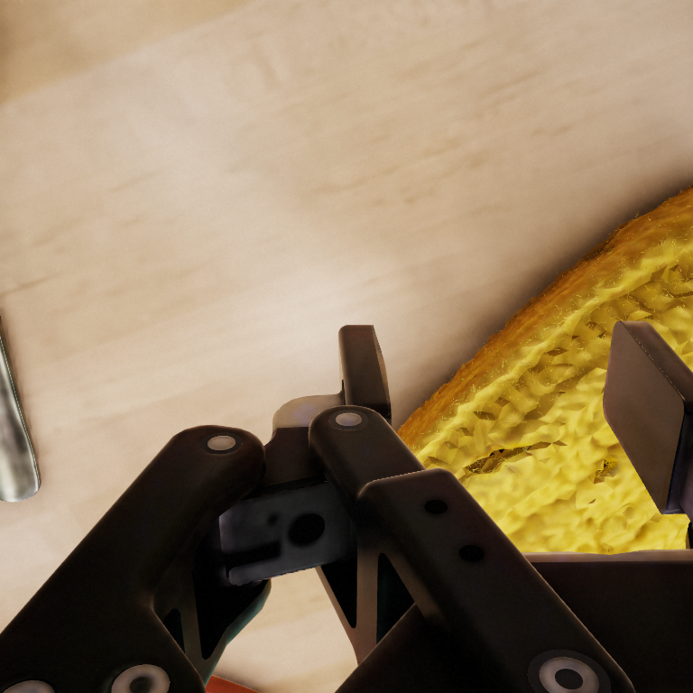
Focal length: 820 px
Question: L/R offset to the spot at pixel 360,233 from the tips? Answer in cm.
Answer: Left: 2.3 centimetres.

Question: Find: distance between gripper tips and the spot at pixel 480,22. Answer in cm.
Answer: Approx. 11.8 centimetres.

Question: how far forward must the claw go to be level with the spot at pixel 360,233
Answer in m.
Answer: Approx. 0.099 metres.

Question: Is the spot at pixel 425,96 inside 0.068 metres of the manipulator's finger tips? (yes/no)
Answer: No.

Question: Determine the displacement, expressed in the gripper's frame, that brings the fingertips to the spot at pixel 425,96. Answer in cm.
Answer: Left: 0.4 centimetres, up: 4.2 centimetres, forward: 9.9 centimetres.

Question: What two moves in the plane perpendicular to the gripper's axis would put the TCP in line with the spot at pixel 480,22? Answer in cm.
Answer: Right: 1.1 centimetres, up: 6.3 centimetres.

